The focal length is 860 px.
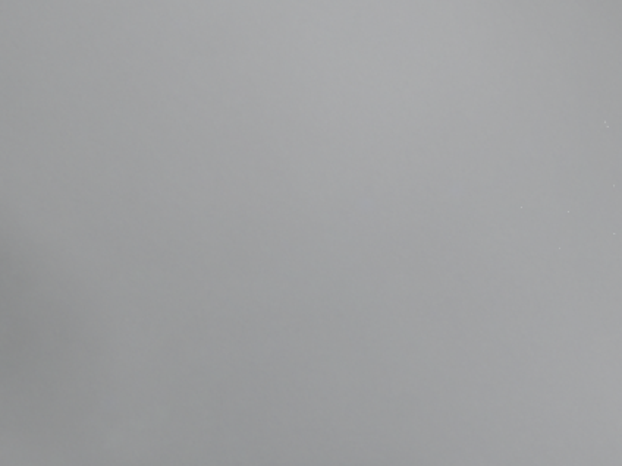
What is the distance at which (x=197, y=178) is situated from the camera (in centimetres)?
27.4

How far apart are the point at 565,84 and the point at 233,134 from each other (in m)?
0.105

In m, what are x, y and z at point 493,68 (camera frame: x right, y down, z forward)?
(0.057, -0.051, 0.273)

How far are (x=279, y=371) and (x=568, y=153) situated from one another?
0.115 m

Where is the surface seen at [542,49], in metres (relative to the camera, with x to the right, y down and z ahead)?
(0.072, -0.057, 0.273)

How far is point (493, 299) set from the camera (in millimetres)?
273

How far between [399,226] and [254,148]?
0.052 meters

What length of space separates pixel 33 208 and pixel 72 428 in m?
0.072

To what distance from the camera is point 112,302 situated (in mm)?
274

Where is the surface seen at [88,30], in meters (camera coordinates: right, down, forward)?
(-0.069, -0.063, 0.274)

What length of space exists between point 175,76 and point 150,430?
0.370 feet

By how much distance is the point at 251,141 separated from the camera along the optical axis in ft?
0.897

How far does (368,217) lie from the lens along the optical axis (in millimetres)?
273

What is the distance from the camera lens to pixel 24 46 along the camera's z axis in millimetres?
274

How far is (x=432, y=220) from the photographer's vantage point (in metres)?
0.273

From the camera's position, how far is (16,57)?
274mm

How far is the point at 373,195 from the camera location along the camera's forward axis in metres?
0.273

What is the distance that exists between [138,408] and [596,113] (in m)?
0.173
